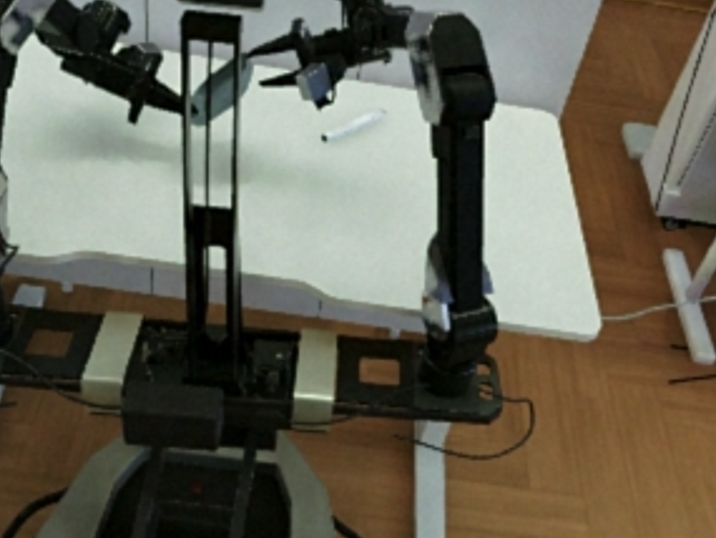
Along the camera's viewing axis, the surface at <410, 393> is 4.1 feet out.
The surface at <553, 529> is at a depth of 6.0 feet.
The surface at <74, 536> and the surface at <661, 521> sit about 4.0 feet from each other.
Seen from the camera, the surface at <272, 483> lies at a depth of 5.2 feet.
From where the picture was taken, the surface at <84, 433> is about 6.0 feet away.
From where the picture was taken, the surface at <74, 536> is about 4.6 feet away.
